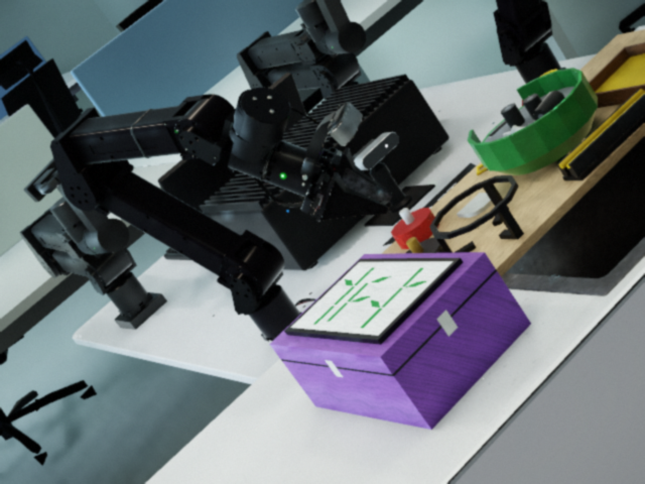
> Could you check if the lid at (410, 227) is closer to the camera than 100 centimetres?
no
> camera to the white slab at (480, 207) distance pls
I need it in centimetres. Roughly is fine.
155
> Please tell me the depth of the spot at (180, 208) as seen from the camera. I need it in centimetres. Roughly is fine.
176
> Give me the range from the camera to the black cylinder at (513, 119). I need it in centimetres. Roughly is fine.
158
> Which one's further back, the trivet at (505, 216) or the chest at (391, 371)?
trivet
